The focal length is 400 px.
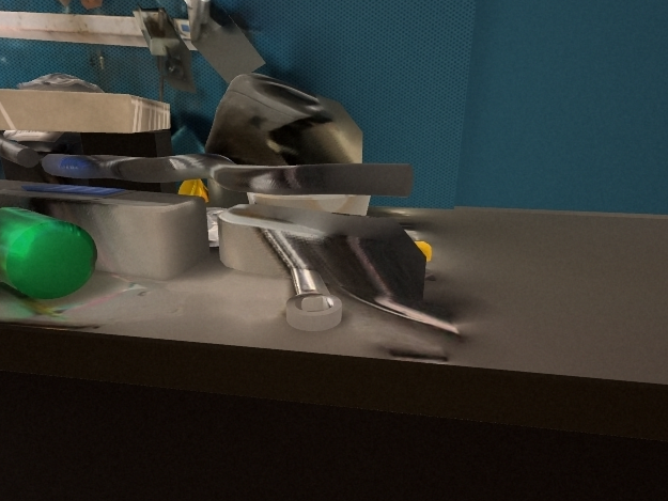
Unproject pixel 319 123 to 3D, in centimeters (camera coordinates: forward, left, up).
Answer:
(59.8, 2.3, 19.0)

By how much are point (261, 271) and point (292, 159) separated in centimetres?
27.7

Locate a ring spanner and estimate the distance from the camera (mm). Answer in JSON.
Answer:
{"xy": [314, 300], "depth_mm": 298}

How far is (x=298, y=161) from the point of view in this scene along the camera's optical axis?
1.970 feet

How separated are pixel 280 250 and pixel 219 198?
0.966ft

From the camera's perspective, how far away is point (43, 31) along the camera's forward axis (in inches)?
26.34

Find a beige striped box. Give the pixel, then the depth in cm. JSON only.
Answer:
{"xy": [97, 110], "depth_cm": 42.6}

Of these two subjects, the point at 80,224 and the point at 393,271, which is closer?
the point at 393,271

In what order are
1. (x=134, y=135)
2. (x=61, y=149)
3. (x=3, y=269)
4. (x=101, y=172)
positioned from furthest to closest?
(x=61, y=149) > (x=134, y=135) > (x=101, y=172) > (x=3, y=269)

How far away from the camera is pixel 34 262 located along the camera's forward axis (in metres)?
0.29

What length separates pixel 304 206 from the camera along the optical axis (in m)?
0.40

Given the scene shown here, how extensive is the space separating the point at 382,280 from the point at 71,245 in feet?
0.81

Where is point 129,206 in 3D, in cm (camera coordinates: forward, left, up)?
(34.3, 17.5, 3.7)

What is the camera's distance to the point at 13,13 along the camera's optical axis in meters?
0.67

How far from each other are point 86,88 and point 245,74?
0.23 m

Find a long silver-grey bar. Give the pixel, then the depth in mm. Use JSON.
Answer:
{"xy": [322, 177], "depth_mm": 311}

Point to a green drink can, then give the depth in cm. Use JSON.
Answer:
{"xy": [45, 253], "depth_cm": 29.8}

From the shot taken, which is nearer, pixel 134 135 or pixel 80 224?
pixel 80 224

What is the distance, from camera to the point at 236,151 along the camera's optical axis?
1.911 feet

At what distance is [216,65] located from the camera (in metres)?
0.64

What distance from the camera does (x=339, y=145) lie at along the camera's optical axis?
59.8 centimetres
